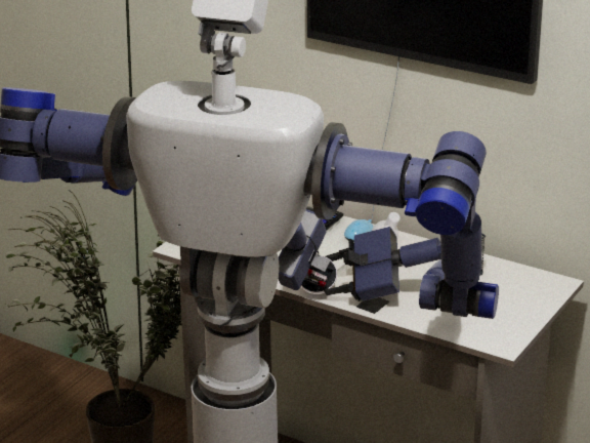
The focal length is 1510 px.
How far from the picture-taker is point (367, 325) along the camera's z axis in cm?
324.0

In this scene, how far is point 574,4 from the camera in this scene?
3133mm

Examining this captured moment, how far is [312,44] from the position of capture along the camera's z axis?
3.522m

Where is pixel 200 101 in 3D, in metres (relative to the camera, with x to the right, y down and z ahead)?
(-0.164, -0.208, 2.612)

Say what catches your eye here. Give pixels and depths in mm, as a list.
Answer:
- potted plant (127,412): 3801 mm

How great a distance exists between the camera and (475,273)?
275.3 cm

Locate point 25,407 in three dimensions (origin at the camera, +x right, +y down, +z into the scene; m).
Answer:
(-0.756, 0.521, 4.224)

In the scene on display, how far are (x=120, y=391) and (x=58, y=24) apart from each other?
964 mm

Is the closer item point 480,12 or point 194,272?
point 194,272

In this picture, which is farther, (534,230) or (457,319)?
(534,230)

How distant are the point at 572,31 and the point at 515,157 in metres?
0.333

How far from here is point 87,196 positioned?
13.539 feet

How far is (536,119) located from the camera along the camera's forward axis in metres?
3.291

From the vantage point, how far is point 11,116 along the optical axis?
8.903ft

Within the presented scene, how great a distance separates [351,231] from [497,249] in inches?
13.25

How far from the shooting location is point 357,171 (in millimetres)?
2528

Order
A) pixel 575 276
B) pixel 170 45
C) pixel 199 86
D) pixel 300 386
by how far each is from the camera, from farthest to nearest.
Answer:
1. pixel 300 386
2. pixel 170 45
3. pixel 575 276
4. pixel 199 86

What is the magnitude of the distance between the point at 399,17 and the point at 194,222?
0.932 meters
